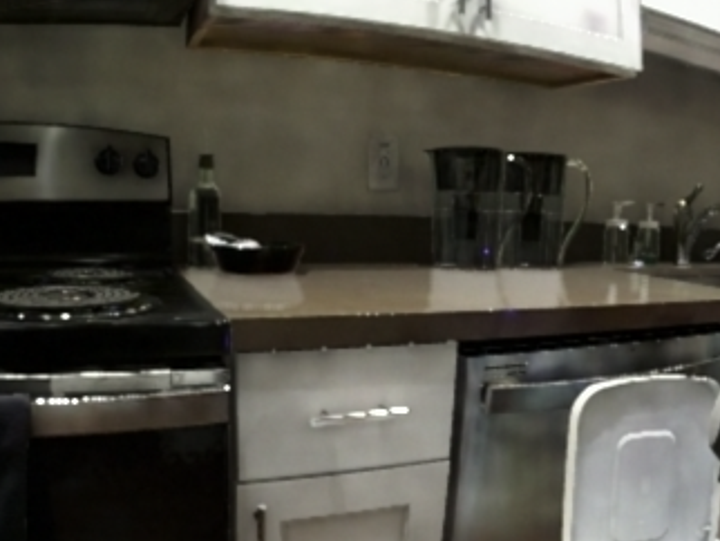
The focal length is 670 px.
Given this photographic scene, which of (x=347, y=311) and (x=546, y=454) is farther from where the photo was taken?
(x=546, y=454)

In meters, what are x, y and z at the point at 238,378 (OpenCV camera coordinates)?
(-0.140, 0.126, 0.764)

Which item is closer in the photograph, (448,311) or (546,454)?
(448,311)

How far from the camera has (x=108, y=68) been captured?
1237mm

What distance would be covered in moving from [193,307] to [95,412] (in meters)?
0.22

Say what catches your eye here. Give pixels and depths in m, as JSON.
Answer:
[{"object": "water pitcher", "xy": [455, 166], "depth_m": 1.379}, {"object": "white bin", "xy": [636, 519], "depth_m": 0.861}]

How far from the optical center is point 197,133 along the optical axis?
1.32 metres

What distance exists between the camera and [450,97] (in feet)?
5.01

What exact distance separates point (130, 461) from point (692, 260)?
5.701 ft

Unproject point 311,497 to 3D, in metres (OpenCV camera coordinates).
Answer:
(-0.058, 0.286, 0.817)

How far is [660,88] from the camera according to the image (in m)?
1.78

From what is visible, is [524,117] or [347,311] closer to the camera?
[347,311]

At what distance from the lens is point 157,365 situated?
72.1 cm

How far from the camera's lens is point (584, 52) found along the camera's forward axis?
4.211 feet

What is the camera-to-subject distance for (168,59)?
4.202ft

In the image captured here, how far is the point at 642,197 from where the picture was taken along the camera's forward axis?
5.864 ft

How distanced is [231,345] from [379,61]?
90.8 cm

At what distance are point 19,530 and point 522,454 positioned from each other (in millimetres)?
675
